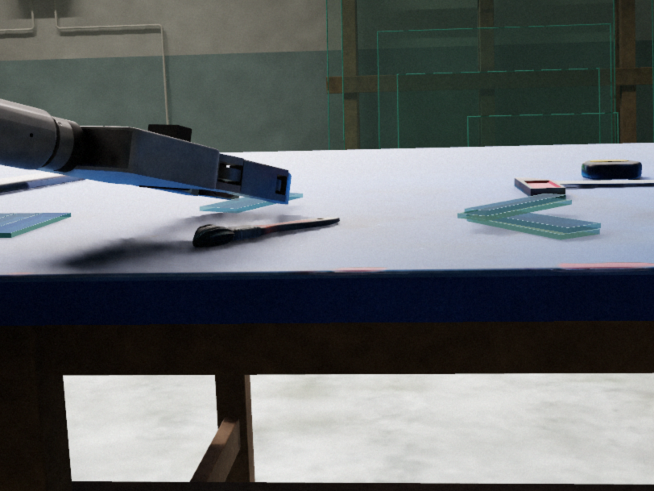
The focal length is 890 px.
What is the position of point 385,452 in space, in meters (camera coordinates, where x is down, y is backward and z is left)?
(0.517, -2.228, -0.146)

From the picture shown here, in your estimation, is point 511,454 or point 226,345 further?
point 511,454

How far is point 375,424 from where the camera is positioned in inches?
94.91

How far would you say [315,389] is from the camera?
8.871 feet

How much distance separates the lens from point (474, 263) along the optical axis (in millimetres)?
718

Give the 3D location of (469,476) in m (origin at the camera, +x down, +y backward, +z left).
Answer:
(0.539, -2.077, -0.332)

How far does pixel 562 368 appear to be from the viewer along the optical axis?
82.0 centimetres

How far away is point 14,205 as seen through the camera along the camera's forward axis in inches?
45.97

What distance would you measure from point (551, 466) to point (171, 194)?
4.266 ft

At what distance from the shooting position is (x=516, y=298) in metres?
0.694

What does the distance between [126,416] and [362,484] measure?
121.6 centimetres

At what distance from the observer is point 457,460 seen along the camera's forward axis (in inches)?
85.26

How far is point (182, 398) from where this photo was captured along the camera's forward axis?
266.3cm

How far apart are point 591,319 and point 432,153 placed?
110.3 cm

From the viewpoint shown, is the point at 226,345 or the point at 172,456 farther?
the point at 172,456

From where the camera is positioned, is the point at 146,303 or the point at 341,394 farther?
the point at 341,394

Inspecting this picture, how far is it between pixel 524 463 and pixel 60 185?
1310mm
